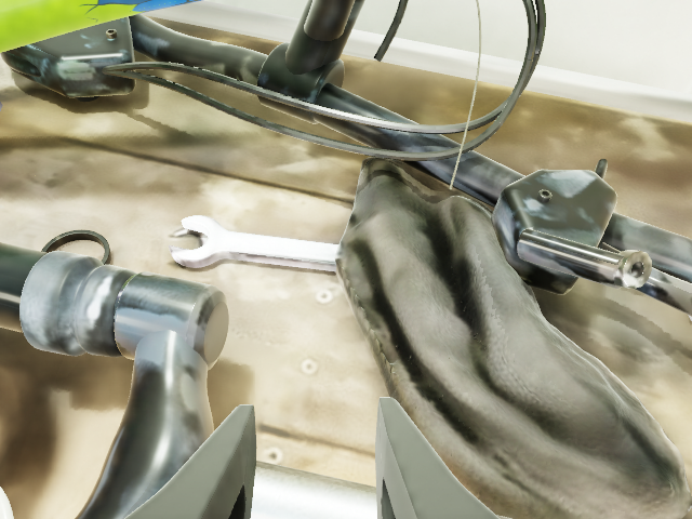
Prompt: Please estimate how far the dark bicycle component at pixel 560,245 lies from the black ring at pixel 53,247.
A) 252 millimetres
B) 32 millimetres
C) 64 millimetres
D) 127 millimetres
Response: A

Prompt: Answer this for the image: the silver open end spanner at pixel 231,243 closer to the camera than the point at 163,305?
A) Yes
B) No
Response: B

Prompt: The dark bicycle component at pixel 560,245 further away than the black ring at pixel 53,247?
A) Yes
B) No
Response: B

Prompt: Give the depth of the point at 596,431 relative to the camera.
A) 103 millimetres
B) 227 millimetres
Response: B

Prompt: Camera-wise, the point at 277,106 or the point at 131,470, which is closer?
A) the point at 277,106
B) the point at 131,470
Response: B

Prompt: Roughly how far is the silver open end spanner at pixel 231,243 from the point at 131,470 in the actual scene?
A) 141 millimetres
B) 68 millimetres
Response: A

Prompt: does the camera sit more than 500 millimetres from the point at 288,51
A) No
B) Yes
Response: A

